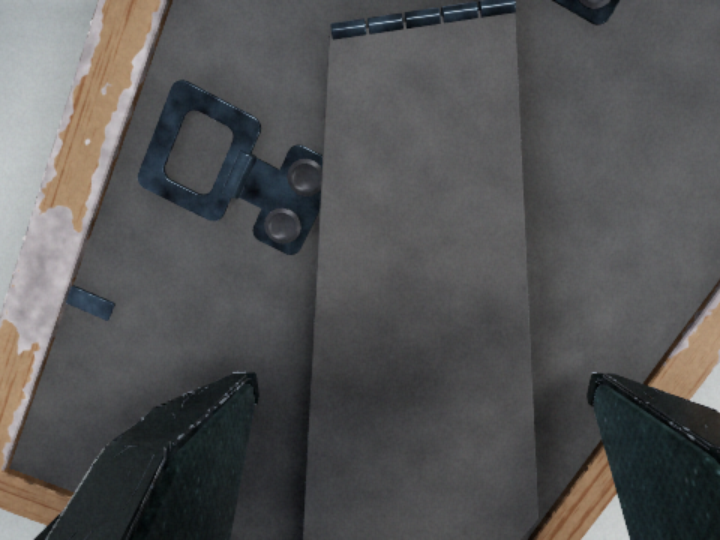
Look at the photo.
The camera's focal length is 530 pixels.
the spot at pixel x=401, y=372 camera range (inches) = 3.7
point-to-point distance the spot at pixel x=206, y=87–the spot at pixel x=459, y=267 (inches) = 2.0
range delta the spot at pixel x=459, y=267 minus the spot at pixel x=654, y=407 (inches) = 0.8
camera depth of the spot at pixel x=206, y=87 (inches) = 3.3
